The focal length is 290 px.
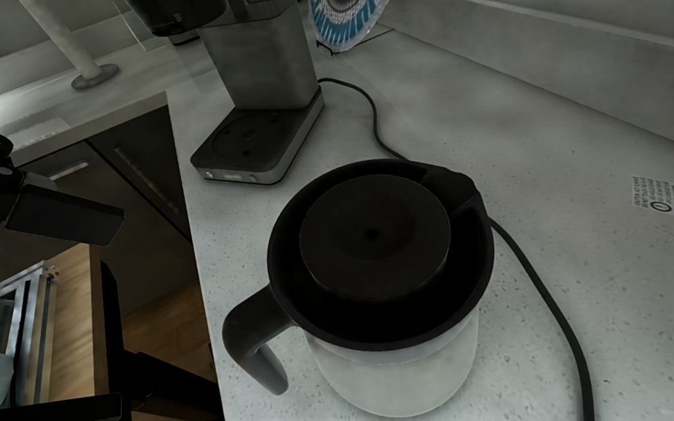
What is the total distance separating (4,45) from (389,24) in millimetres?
1445

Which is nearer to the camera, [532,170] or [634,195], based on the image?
[634,195]

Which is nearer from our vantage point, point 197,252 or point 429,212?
point 429,212

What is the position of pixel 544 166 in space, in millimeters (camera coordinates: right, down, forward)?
(284, -61, 401)

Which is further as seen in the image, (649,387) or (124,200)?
(124,200)

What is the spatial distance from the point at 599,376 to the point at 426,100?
18.43 inches

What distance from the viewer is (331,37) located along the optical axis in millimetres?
778

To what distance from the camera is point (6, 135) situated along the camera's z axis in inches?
34.33

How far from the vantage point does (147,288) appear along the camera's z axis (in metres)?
1.301

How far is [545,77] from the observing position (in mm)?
495

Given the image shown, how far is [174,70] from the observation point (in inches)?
37.19

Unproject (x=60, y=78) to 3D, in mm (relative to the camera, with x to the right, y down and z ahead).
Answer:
(-1087, -518, 1149)

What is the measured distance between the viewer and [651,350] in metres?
0.251

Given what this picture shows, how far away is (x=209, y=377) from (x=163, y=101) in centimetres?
107.0

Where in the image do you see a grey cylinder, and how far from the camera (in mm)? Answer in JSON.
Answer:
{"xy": [64, 41], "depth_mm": 941}

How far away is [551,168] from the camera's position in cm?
39.6

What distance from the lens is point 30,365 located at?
1.495 ft

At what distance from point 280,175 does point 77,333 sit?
46.0 cm
